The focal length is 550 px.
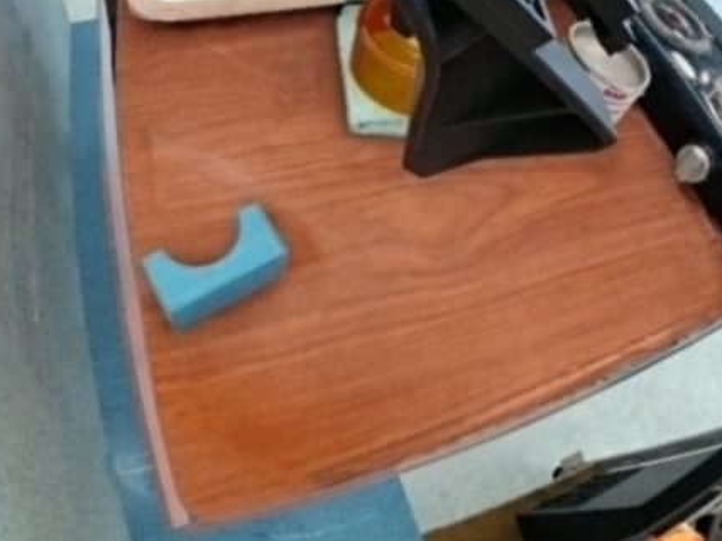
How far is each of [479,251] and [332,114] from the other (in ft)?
0.401

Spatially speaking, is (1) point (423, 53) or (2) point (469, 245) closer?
(1) point (423, 53)

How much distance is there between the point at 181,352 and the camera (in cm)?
25.1

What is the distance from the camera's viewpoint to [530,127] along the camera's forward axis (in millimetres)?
171

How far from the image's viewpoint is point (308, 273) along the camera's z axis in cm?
28.2

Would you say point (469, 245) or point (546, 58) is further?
point (469, 245)

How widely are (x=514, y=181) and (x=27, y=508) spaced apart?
33.7 cm

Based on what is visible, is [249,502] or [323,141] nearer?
[249,502]

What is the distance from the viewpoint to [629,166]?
366 millimetres

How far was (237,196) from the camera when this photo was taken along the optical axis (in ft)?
0.956

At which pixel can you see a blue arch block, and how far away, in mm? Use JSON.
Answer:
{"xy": [254, 232], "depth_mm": 252}

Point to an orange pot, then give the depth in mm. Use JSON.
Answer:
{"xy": [396, 81], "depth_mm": 304}

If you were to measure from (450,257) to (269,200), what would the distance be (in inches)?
4.12

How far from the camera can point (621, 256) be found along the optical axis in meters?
0.329

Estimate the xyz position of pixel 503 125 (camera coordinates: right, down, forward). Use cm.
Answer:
(4.7, -4.7, 17.2)

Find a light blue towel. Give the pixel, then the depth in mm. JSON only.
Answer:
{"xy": [374, 117], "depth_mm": 323}

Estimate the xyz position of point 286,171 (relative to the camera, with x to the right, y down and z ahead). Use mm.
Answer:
(-42, -56, 304)

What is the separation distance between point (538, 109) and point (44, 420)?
1.006ft

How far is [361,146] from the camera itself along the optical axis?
322 millimetres

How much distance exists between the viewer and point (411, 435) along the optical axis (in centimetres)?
25.8
